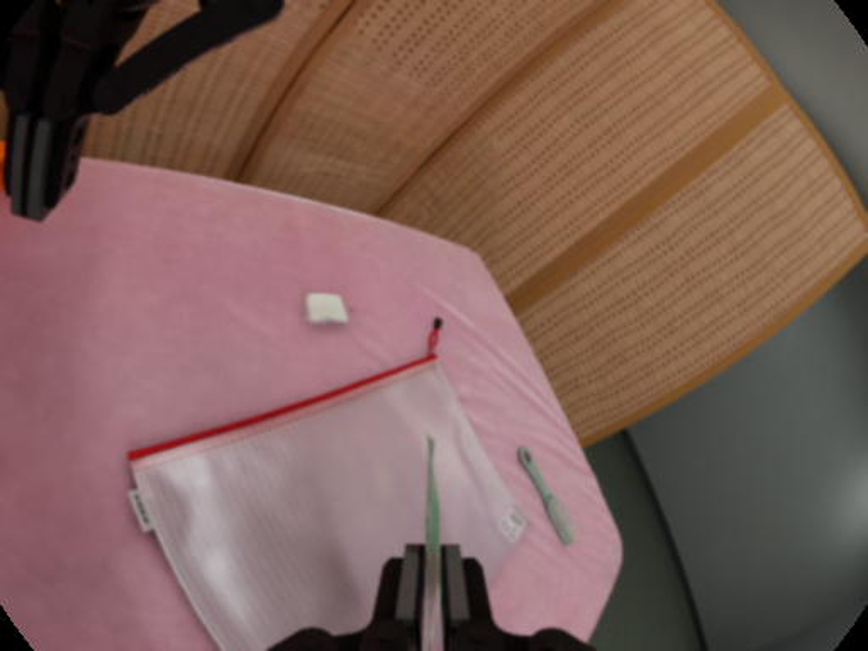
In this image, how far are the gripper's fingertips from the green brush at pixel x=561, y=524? The green brush is 41.0 cm away.
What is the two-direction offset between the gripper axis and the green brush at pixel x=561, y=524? It's 17.9 cm to the right and 21.8 cm down.
